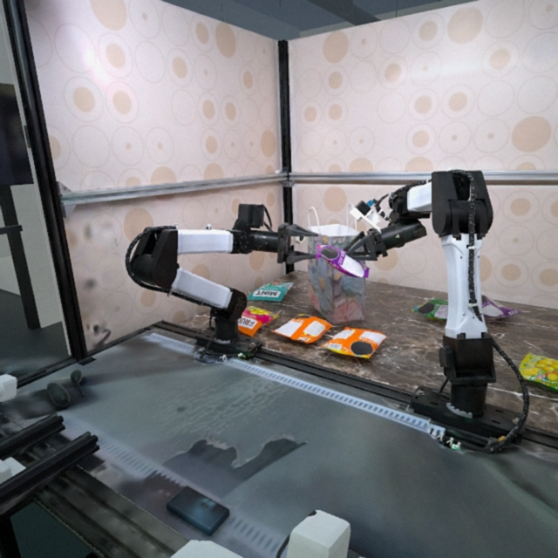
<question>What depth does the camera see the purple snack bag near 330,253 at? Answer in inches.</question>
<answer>Estimated at 41 inches.</answer>
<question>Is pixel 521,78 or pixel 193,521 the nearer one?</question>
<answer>I'd say pixel 193,521.</answer>
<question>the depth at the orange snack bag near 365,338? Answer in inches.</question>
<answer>The depth is 43 inches.</answer>
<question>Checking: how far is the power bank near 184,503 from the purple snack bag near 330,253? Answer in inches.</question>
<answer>I'd say 25 inches.</answer>
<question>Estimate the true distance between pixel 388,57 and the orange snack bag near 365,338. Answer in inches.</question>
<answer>40 inches or so.</answer>
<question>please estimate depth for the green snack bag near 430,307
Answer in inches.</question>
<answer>Its depth is about 51 inches.</answer>
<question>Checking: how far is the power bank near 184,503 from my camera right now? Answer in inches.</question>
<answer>The depth is 24 inches.</answer>
